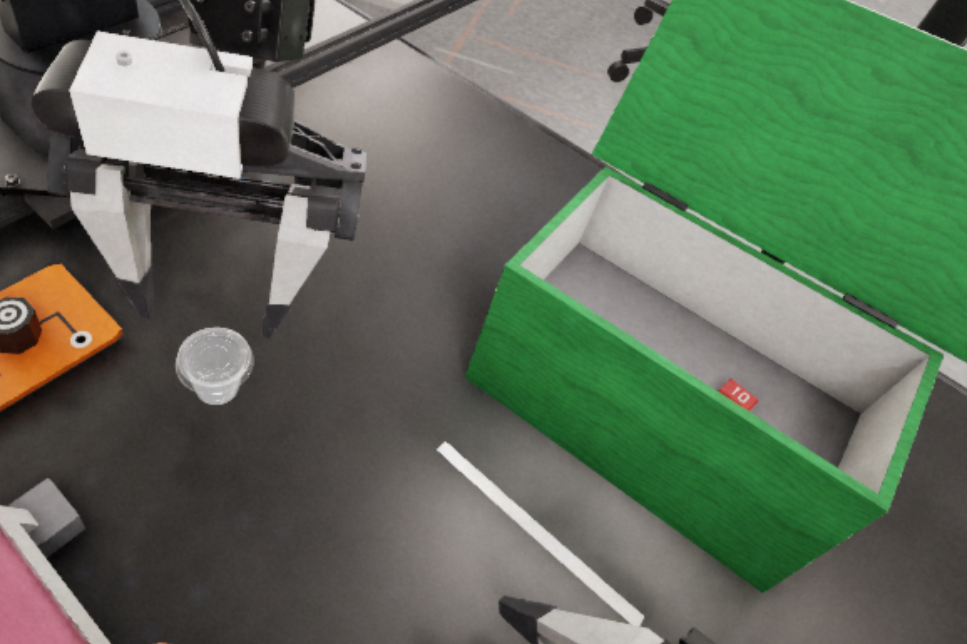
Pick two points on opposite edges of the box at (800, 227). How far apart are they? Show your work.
Actual span ≈ 29.3 cm
Opposite edges: (635, 499), (921, 30)
Apparent span = sqrt((921 - 635)^2 + (499 - 30)^2) = 549 px
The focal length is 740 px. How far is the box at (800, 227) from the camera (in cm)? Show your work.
Distance = focal length * actual span / apparent span = 740 * 29.3 / 549 = 39.5 cm
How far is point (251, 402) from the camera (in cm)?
47.4
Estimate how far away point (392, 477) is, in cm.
45.1
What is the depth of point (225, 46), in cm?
33.7
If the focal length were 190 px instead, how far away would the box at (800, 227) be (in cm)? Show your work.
Distance = focal length * actual span / apparent span = 190 * 29.3 / 549 = 10.1 cm
